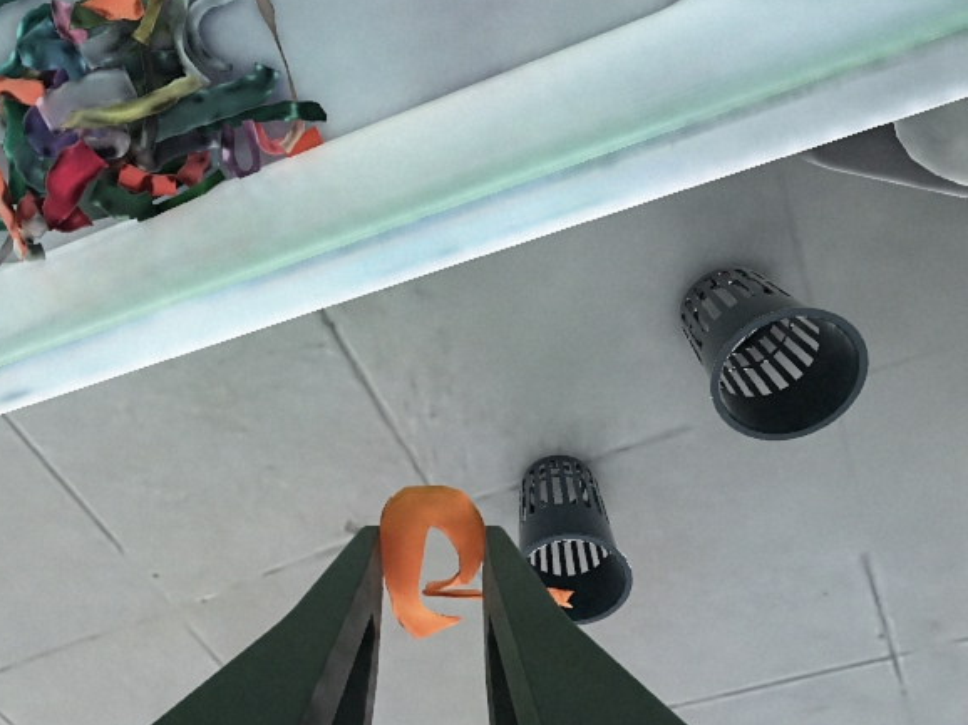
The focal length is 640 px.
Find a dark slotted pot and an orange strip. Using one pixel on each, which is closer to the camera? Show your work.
Dark slotted pot: pixel (838, 379), depth ≈ 36.0 cm
Orange strip: pixel (406, 545), depth ≈ 11.1 cm
Depths: 11.1 < 36.0
Closer: orange strip
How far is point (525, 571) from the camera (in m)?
0.092
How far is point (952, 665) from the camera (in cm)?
57.0
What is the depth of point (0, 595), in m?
0.650
